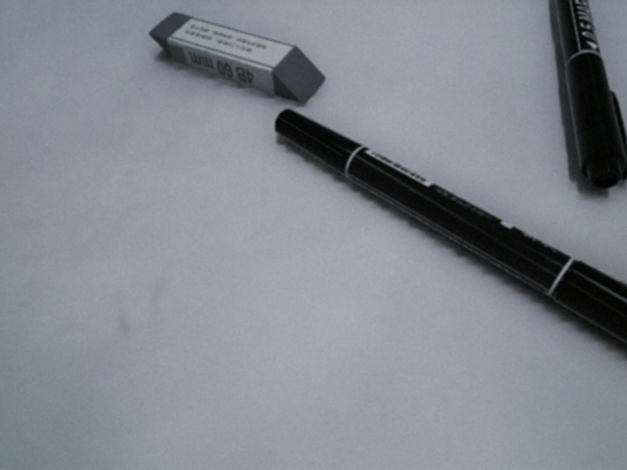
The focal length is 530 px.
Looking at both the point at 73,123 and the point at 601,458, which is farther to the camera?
the point at 73,123

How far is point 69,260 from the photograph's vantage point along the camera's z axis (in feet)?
0.481

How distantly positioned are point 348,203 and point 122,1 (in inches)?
5.88

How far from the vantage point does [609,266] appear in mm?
132

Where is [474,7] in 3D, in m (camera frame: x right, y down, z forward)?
(0.062, -0.087, 0.204)

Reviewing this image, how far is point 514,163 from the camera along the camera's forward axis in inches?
6.09

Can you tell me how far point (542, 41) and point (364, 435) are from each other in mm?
151

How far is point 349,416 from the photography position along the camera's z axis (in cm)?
11.5

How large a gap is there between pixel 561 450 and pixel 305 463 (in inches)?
2.06

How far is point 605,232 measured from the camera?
138 mm

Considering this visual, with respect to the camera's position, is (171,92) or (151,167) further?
(171,92)

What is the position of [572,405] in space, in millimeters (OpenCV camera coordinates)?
(55, 36, 113)

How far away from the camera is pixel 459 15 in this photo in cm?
20.1

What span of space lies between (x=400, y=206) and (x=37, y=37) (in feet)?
0.558

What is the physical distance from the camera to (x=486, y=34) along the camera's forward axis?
193 millimetres

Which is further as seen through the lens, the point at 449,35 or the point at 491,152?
the point at 449,35

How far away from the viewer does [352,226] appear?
14.6 centimetres
